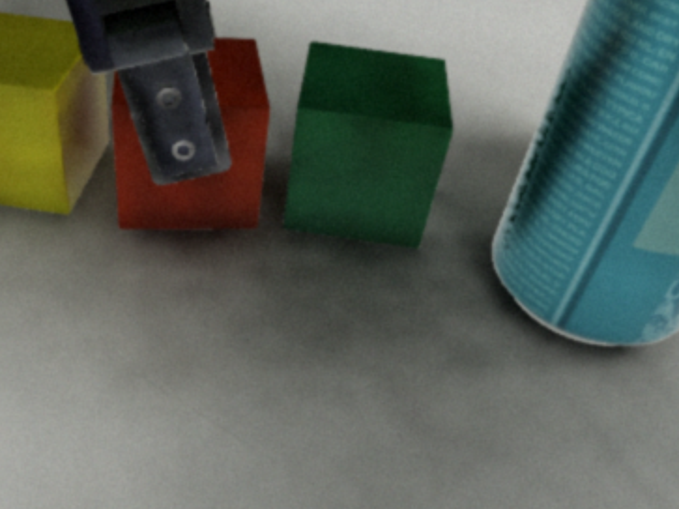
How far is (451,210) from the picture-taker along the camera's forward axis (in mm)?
287

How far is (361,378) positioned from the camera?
0.707 feet

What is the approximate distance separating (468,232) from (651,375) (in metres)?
0.078

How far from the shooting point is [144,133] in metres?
0.184

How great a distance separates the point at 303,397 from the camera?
0.207 m

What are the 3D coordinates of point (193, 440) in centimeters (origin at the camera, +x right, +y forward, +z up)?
(-3.9, 19.0, -4.9)

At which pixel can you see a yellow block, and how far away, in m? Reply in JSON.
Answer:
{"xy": [0, 137], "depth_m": 0.229}

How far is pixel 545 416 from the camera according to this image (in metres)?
0.216

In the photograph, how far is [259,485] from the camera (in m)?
0.183

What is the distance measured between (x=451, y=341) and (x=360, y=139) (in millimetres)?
70

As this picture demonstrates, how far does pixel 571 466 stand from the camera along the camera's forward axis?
0.204m

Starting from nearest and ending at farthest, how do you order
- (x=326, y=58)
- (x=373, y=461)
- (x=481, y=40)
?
(x=373, y=461) → (x=326, y=58) → (x=481, y=40)

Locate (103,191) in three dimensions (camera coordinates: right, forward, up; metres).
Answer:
(-0.087, 0.263, 0.023)

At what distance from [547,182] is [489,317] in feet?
0.164

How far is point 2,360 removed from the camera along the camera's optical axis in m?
0.198

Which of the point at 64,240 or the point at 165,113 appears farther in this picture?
the point at 64,240

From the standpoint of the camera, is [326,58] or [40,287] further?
[326,58]

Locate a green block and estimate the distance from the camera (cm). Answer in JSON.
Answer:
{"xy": [386, 161], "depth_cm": 24.1}
